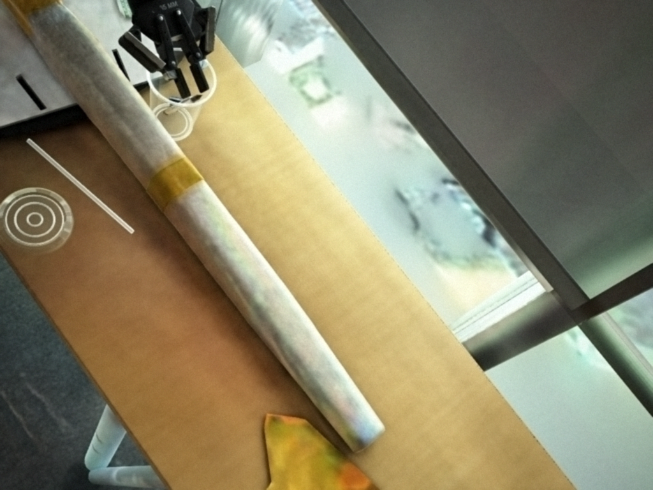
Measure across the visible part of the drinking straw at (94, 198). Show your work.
Physical size ≈ 19.4 cm
Opposite edges: (27, 139), (133, 232)
Size in the image = √((133 − 27)² + (232 − 139)²) = 141 px
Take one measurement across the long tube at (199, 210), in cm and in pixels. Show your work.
Physical size ≈ 7.2 cm
Opposite edges: (176, 229), (217, 197)
Size in the image = √((217 − 176)² + (229 − 197)²) = 52 px
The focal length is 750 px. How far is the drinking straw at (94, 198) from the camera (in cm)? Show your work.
Distance from the camera = focal length × physical size / size in the image = 750 × 19.4 / 141 = 103.2 cm
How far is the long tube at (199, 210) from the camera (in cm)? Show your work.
Distance from the camera = focal length × physical size / size in the image = 750 × 7.2 / 52 = 103.8 cm
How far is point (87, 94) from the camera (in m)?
1.026
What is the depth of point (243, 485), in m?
0.945
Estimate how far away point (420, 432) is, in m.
1.046
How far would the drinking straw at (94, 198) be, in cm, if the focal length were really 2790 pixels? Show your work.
Distance from the camera = focal length × physical size / size in the image = 2790 × 19.4 / 141 = 383.9 cm
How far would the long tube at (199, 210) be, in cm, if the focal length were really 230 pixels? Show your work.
Distance from the camera = focal length × physical size / size in the image = 230 × 7.2 / 52 = 31.8 cm
